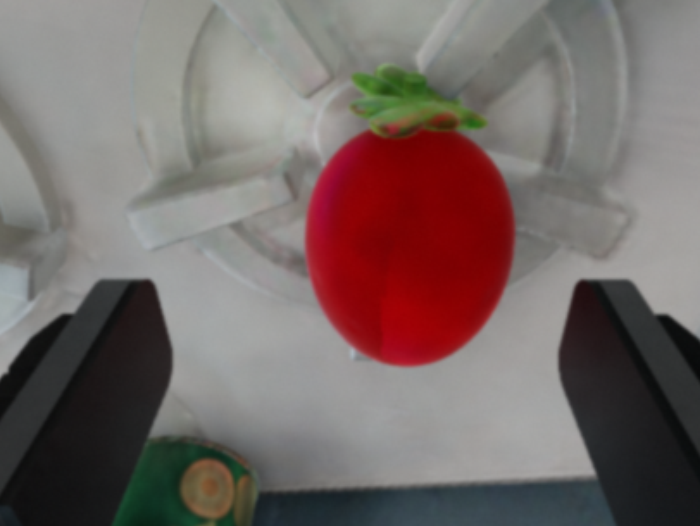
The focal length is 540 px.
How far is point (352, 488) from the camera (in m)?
0.240
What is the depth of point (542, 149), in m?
0.153
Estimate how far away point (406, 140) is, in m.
0.108
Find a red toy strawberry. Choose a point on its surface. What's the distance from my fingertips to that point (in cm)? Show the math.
Where the fingertips would meet: at (365, 322), depth ≈ 8.8 cm
Red toy strawberry: at (376, 268), depth ≈ 10.2 cm
Forward = object depth - fingertip depth = 10.2 - 8.8 = 1.4 cm
Right of the fingertips ≈ 0.2 cm
Down from the fingertips ≈ -0.7 cm
Straight-line distance = sqrt(forward^2 + right^2 + down^2) = sqrt(1.4^2 + 0.2^2 + (-0.7)^2) = 1.6 cm
